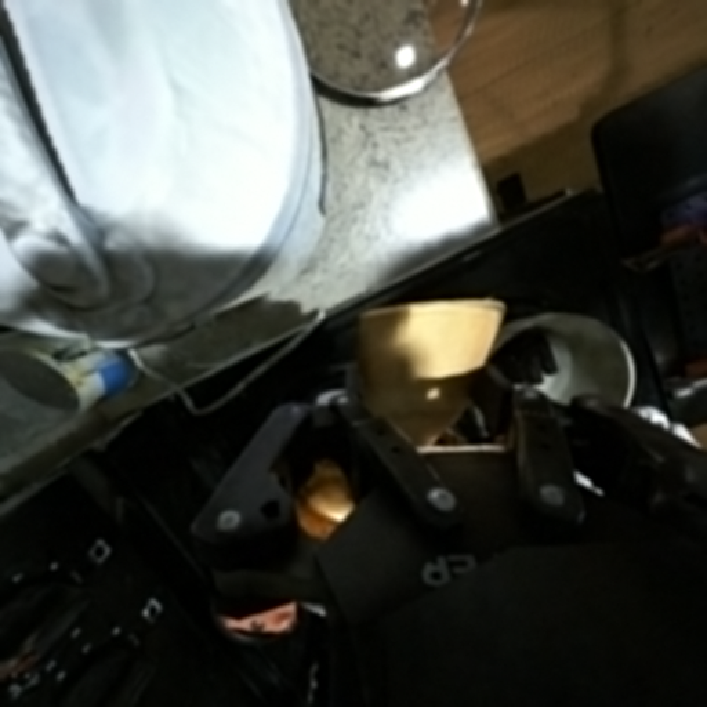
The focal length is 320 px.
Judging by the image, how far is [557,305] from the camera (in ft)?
1.243

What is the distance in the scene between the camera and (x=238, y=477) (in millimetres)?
86

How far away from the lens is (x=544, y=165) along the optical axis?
1.148 meters

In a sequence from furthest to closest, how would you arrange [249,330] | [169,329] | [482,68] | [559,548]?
[482,68] → [249,330] → [169,329] → [559,548]

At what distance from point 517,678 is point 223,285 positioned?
192 mm

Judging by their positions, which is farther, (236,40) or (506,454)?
(236,40)

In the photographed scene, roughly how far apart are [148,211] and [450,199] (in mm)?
340

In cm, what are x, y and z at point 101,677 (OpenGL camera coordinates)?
(-17.4, -22.4, -22.2)

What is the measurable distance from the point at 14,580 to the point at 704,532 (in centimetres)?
35.6

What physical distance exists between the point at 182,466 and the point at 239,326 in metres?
0.191

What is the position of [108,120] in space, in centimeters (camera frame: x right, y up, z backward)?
(-12.6, 12.0, -16.5)

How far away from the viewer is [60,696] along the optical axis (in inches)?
8.45

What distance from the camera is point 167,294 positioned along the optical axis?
0.178 m

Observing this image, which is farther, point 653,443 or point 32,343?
point 32,343

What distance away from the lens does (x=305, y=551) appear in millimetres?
75

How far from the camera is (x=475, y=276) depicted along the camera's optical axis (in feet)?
1.228

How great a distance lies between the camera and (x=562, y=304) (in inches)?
14.92

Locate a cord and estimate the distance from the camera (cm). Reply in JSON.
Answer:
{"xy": [207, 409], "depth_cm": 38.1}
